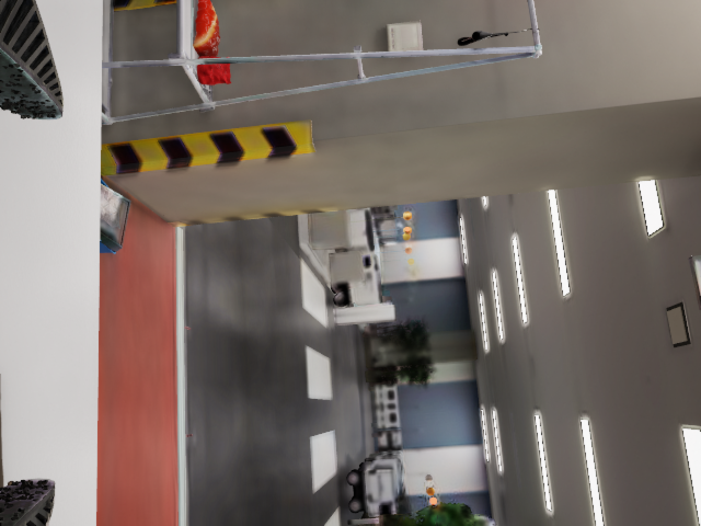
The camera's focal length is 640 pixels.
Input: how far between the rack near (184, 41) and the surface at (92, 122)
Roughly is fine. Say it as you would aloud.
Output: one hundred fifty-four centimetres
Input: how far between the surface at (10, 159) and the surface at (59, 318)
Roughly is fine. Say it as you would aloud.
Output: thirteen centimetres
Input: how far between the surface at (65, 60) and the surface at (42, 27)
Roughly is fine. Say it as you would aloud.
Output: forty-six centimetres
